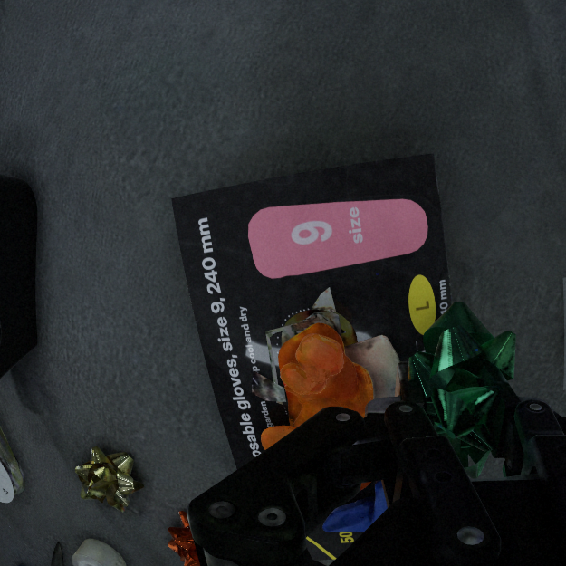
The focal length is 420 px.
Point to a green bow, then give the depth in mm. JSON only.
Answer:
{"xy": [450, 349], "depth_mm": 126}

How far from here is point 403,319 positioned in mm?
191

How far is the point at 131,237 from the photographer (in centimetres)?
27.3

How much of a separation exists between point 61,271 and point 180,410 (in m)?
0.137

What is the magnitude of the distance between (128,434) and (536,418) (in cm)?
30.0

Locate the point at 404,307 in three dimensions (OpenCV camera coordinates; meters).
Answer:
(0.057, 0.012, 0.190)

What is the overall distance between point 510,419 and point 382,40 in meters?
0.219

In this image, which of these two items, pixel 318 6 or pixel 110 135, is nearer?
pixel 318 6

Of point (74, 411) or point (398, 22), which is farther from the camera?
point (74, 411)

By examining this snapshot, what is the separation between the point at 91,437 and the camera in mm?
320

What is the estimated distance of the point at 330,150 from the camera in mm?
239

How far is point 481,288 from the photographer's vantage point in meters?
0.238

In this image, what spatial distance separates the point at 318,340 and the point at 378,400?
0.043 m

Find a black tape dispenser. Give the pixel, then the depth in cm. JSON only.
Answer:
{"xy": [1, 260], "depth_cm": 25.0}

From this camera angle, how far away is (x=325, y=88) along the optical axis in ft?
0.760

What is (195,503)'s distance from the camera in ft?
0.254

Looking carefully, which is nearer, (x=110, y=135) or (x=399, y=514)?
(x=399, y=514)

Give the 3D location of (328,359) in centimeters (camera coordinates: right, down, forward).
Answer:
(1.8, 3.1, 16.7)

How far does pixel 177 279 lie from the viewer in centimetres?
27.3
